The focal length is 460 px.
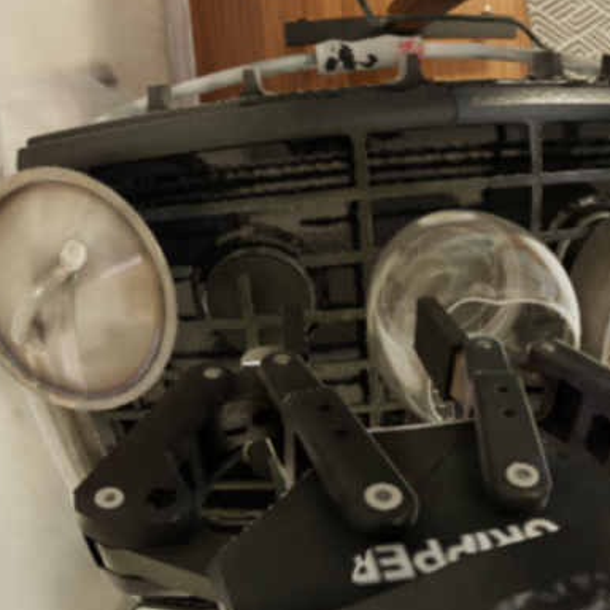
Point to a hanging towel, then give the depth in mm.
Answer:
(374,57), 436 mm

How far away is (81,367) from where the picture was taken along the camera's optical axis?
330 mm

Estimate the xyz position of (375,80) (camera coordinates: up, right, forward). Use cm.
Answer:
(60.6, 19.8, 114.5)

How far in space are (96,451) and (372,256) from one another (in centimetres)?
49.6

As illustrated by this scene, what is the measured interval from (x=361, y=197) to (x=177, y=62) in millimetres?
919

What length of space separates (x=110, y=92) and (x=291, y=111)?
1.722 feet

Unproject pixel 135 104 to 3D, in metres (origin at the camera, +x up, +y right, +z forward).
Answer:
(0.223, -0.192, 0.463)

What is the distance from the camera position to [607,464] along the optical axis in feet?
0.307

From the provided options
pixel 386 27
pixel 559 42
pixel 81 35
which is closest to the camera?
pixel 81 35

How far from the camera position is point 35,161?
1.118 ft

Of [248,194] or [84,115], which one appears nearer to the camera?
[248,194]

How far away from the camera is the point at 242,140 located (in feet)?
1.093

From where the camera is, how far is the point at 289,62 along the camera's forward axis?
0.444 m

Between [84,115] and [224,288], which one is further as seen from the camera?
[84,115]

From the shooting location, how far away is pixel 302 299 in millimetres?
428

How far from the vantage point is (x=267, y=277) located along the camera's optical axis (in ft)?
1.373

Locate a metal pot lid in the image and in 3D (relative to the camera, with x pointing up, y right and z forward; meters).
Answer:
(86, 296), at (0.003, -0.154, 0.303)

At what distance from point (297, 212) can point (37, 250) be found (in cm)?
23.1

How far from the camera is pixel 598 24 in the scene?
3.363 ft

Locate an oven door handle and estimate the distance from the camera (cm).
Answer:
(307, 61), 44.3 cm
